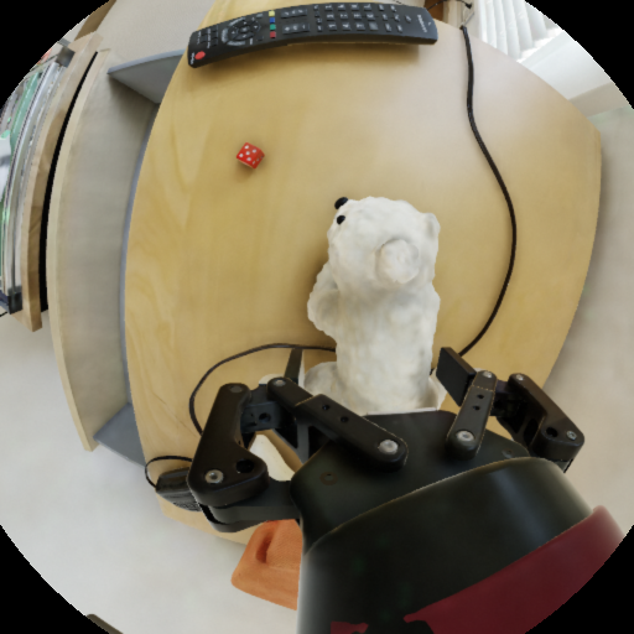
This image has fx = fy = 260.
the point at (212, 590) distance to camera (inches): 10.6
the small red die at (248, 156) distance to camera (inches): 6.3
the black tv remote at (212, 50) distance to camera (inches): 4.7
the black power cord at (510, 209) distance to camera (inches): 6.7
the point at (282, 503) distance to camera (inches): 2.4
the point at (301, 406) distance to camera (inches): 3.5
